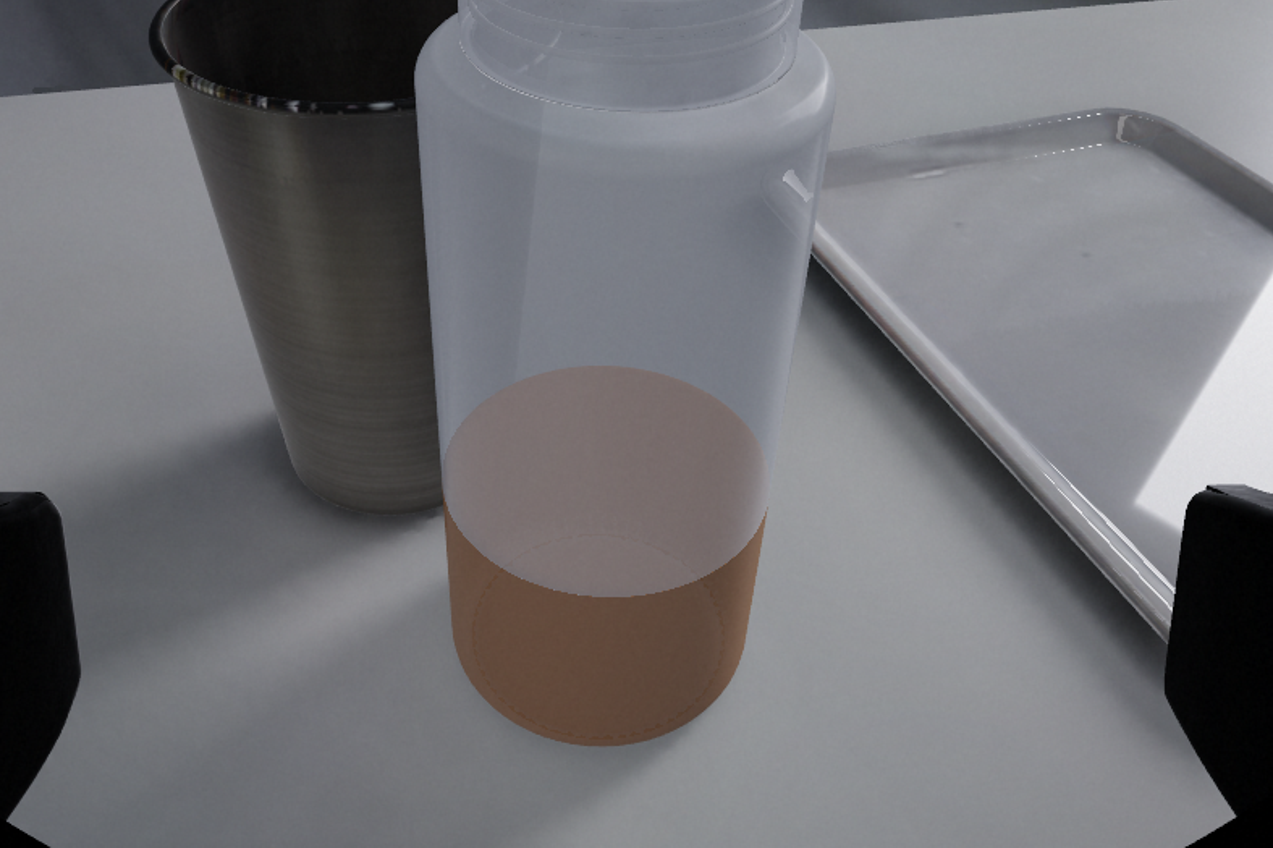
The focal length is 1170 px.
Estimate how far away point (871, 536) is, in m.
0.307
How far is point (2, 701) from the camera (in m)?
0.095
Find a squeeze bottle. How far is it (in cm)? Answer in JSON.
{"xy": [554, 329], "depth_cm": 18.4}
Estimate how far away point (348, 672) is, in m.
0.267
